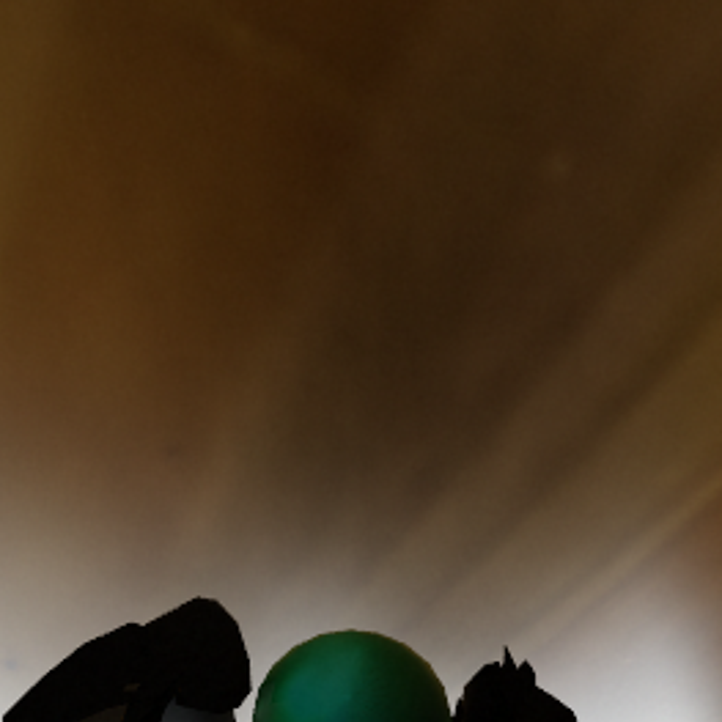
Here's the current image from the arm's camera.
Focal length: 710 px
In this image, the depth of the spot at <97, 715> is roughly 0.06 m.
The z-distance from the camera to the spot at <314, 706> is 0.07 m.
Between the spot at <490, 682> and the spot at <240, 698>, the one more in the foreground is the spot at <240, 698>.
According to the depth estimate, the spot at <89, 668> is 0.06 m from the camera.
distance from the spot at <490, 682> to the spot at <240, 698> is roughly 0.04 m
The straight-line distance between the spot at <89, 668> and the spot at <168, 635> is 0.01 m.
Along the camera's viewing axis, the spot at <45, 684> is 0.06 m out.
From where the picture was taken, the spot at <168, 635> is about 0.07 m away.
